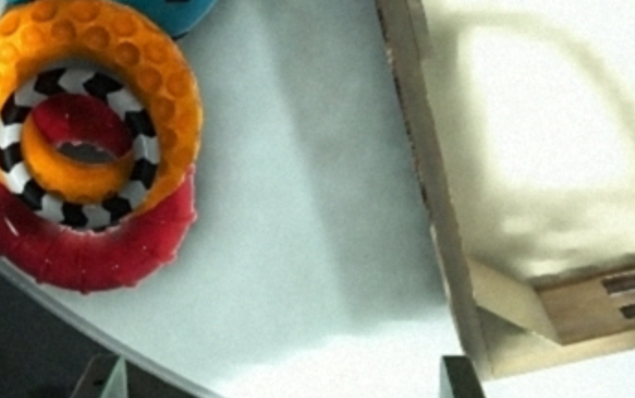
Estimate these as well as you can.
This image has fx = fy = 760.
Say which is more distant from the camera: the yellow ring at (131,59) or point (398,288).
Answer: point (398,288)
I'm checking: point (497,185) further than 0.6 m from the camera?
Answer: No
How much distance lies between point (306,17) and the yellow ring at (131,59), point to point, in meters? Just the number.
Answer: 0.078
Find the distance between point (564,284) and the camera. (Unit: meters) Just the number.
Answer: 0.338
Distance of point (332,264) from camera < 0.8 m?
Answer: Yes
